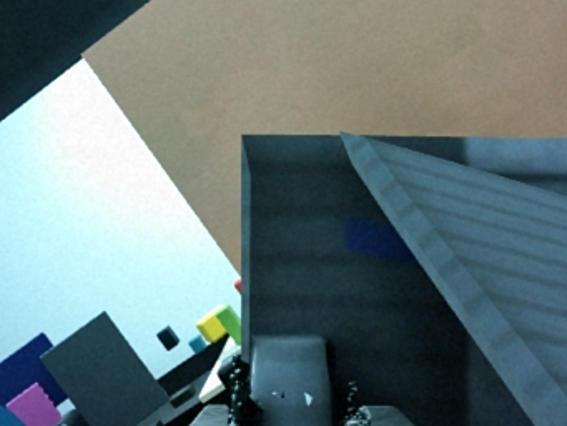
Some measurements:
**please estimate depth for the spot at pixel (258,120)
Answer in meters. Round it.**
Roughly 1.01 meters.

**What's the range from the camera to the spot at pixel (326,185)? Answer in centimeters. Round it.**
The spot at pixel (326,185) sits about 14 centimeters away.

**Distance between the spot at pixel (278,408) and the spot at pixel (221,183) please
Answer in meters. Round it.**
Somewhere around 0.89 meters.

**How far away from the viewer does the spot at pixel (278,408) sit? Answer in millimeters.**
129 millimeters, roughly.

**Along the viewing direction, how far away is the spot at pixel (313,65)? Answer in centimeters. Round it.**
Maybe 99 centimeters.

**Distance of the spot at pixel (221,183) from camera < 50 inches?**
yes

